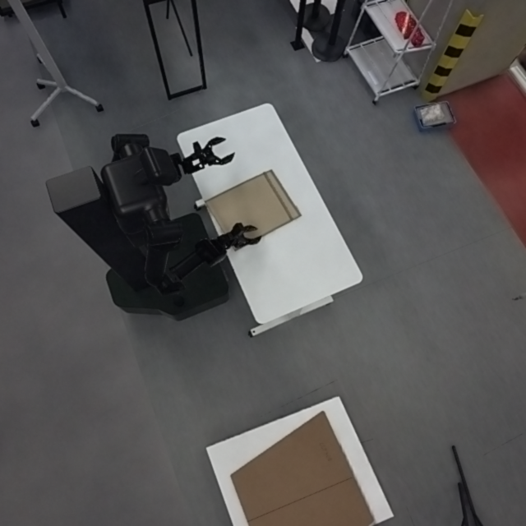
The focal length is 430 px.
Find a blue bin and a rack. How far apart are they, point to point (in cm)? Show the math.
Blue bin: at (423, 123), depth ≈ 342.3 cm
Rack: at (392, 39), depth ≈ 315.9 cm
Difference across the image ≈ 62.7 cm
Depth difference = 342.3 - 315.9 = 26.4 cm
Distance = sqrt(difference across the image^2 + depth difference^2) = sqrt(62.7^2 + 26.4^2) = 68.0 cm
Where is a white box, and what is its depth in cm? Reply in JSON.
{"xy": [250, 441], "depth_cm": 258.1}
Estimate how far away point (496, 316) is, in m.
2.980
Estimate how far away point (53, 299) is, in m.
2.923
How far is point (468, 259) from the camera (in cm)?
311.3
